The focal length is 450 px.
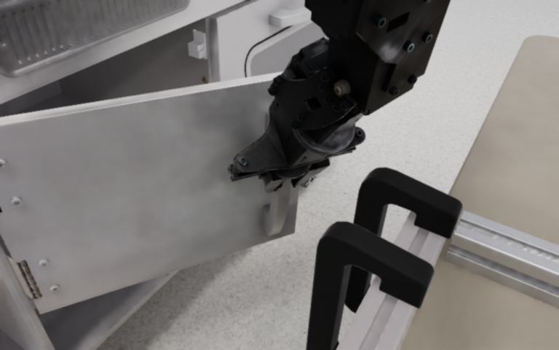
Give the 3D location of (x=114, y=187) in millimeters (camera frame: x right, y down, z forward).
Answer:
(-119, 9, 325)

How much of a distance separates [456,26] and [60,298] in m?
1.528

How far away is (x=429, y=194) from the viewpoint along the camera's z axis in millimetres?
209

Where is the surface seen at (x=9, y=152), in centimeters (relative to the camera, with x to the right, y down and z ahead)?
(-16.6, -1.4, 27.6)

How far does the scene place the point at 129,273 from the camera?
1.258ft

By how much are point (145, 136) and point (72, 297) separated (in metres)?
0.161

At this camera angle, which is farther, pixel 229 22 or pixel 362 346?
pixel 229 22

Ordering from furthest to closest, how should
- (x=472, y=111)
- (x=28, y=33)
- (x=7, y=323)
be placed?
(x=472, y=111)
(x=7, y=323)
(x=28, y=33)

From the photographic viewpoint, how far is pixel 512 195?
0.268 m

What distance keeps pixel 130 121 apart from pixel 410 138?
0.784m

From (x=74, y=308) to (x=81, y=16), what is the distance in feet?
1.061

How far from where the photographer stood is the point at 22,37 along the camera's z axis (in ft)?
0.882

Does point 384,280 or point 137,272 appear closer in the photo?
point 384,280

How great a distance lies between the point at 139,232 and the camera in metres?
0.361

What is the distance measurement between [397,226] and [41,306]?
564mm

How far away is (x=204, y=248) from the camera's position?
406 millimetres

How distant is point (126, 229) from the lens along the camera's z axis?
0.353 metres

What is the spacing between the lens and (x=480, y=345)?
0.191 m

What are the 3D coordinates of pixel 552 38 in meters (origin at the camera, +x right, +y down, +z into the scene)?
(0.281, -0.140, 0.462)

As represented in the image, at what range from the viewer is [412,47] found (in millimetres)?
180

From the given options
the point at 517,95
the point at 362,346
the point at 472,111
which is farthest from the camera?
the point at 472,111

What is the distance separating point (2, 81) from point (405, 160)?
0.773 metres
